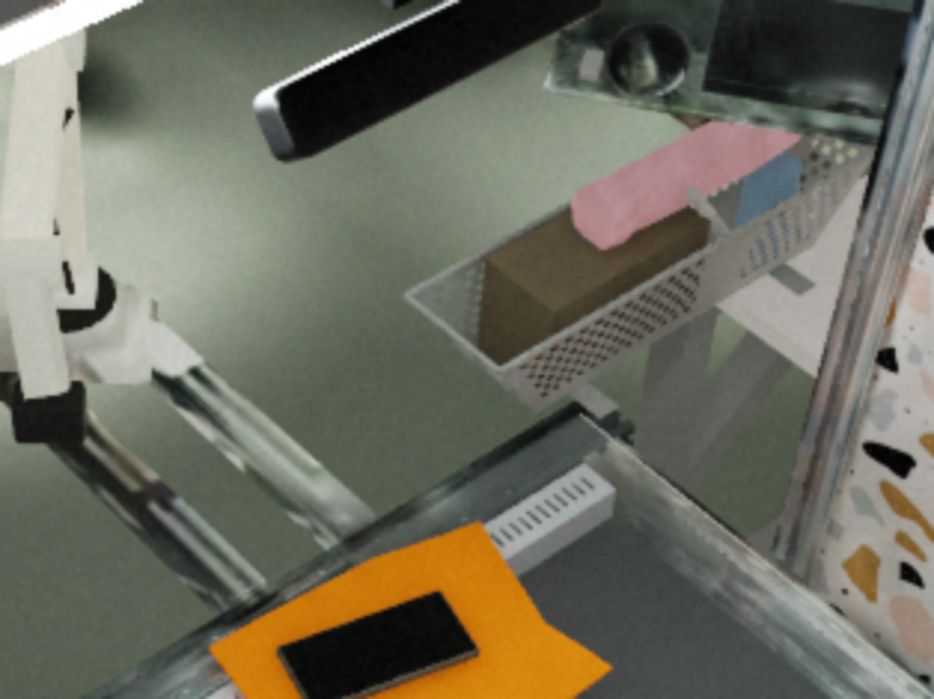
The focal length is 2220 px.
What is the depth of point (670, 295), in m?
2.077
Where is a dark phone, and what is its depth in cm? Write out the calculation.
Location: (397, 661)
Opposite edges: (292, 683), (460, 622)
Span in pixels = √((460 − 292)² + (683 − 622)²) = 179 px
Actual span ≈ 15.6 cm
Depth = focal length × actual span / span in pixels = 2220 × 15.6 / 179 = 193.5 cm
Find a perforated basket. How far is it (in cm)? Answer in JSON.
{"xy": [801, 233], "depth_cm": 222.7}
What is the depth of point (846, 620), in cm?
189.4
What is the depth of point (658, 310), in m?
2.083
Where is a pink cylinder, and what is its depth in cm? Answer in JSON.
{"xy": [712, 168], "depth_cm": 205.8}
